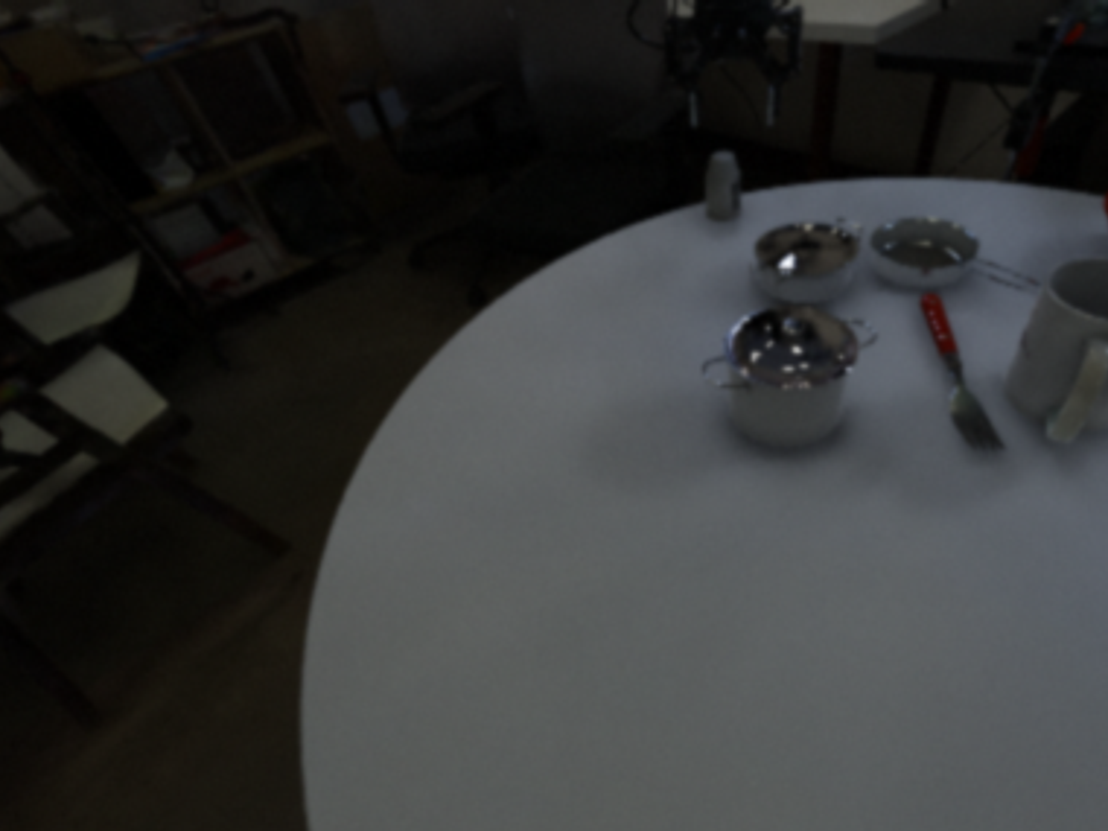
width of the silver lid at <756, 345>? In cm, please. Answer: Approx. 9.3 centimeters.
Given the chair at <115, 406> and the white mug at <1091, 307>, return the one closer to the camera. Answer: The white mug.
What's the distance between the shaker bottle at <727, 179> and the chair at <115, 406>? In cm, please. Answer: Approx. 135.4 centimeters.
